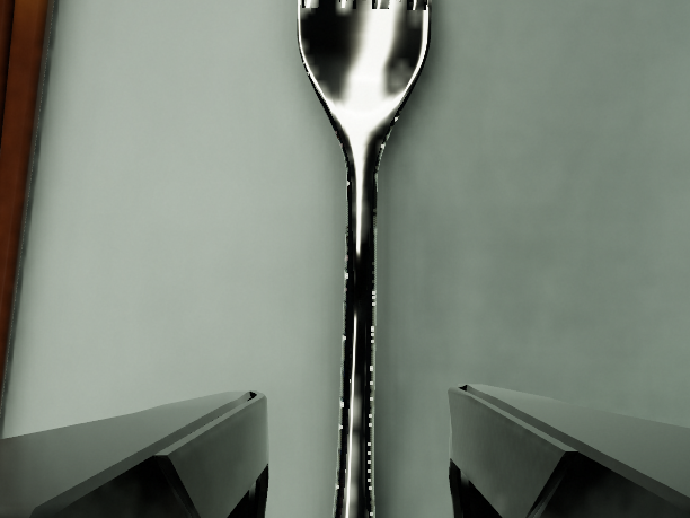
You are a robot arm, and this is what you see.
Depth estimate for the spot at pixel (471, 456), please. (in meters) Return JSON.
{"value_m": 0.093}
how far away is the silver fork near (357, 51) from the camera in this shot
(in meters) Return JSON.
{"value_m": 0.164}
Distance of the spot at pixel (155, 36) relative to the silver fork near (357, 51) (meters)? Return JSON.
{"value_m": 0.039}
Work out whether the spot at pixel (155, 36) or the spot at pixel (185, 409) is the more distant one. Return JSON.
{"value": "spot at pixel (155, 36)"}
If I'm looking through this camera, how far away is the spot at pixel (108, 367) (meters)? Return JSON.
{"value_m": 0.186}
What distance is there between the spot at pixel (108, 367) and the spot at pixel (681, 63) (meters)? Return JSON.
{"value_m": 0.129}
Which is closer to the camera if you compare the spot at pixel (149, 468) and the spot at pixel (681, 63)? Return JSON.
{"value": "spot at pixel (149, 468)"}
